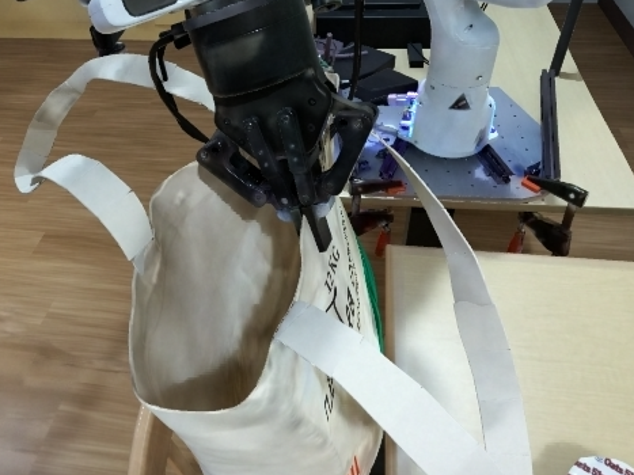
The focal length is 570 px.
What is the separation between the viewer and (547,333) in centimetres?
91.0

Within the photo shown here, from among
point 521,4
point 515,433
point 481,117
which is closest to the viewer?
point 515,433

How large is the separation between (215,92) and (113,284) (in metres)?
1.765

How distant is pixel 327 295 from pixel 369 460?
7.02 inches

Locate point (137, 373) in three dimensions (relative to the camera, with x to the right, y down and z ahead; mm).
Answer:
(-105, 80, 325)

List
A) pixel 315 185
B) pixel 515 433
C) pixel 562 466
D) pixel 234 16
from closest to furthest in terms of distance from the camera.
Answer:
1. pixel 234 16
2. pixel 315 185
3. pixel 515 433
4. pixel 562 466

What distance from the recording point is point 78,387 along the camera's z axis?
1.672 metres

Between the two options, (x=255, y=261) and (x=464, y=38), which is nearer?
(x=255, y=261)

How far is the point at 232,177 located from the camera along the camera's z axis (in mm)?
386

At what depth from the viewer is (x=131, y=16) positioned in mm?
284

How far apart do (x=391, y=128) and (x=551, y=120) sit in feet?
1.051

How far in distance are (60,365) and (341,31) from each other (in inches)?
51.49

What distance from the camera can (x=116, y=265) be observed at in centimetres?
201.9

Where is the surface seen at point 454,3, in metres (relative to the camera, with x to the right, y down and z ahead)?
(0.219, -0.380, 0.928)

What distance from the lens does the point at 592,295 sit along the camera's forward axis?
96.3cm

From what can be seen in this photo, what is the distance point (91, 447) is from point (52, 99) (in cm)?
128.5

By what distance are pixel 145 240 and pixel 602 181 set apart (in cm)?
99.2

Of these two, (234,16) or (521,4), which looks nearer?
(234,16)

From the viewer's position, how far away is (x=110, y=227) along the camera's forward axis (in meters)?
0.363

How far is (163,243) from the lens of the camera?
1.396ft

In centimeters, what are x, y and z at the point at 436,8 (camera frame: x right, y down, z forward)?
(19.2, -37.5, 93.5)

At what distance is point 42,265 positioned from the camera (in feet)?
6.606

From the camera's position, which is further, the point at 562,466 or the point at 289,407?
the point at 562,466
